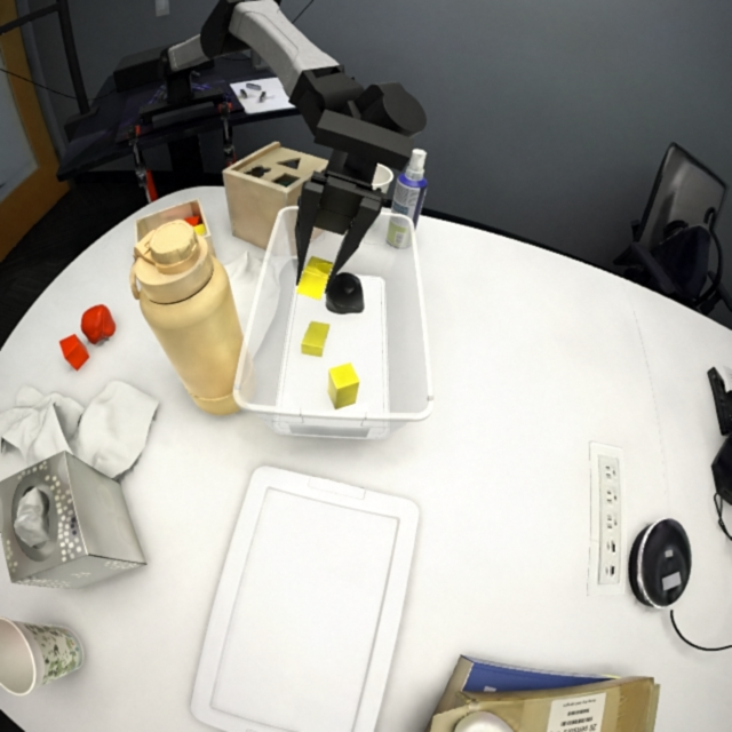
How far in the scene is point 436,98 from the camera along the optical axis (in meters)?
1.256

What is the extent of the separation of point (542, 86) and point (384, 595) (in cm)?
171.6

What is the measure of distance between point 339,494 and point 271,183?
0.446 metres

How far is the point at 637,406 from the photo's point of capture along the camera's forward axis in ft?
1.735

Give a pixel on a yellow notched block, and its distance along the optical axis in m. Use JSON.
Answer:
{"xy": [317, 283], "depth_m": 0.408}

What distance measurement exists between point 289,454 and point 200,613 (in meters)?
0.225

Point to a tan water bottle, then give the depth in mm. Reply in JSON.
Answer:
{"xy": [211, 339], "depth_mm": 323}

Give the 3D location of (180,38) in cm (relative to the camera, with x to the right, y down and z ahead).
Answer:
(-87.9, -155.0, 108.7)

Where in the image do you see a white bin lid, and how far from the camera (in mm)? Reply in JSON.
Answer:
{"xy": [302, 643], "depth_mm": 312}

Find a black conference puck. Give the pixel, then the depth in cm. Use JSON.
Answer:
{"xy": [657, 561], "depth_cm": 35.8}

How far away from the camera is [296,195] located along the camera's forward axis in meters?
0.510

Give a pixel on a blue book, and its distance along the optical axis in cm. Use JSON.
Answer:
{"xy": [524, 678], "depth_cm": 27.4}

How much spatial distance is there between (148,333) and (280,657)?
0.481 metres

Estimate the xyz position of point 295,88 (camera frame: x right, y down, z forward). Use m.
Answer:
(-0.085, -0.336, 0.352)

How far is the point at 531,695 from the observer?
239 mm

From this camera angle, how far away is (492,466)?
452 mm

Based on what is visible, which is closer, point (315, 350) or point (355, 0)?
point (315, 350)

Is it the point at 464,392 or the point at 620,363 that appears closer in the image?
the point at 464,392

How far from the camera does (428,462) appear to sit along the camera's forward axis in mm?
447

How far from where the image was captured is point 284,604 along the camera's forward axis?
13.11 inches

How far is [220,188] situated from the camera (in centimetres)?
71.6

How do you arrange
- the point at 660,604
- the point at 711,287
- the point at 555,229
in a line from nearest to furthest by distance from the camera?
the point at 660,604
the point at 711,287
the point at 555,229
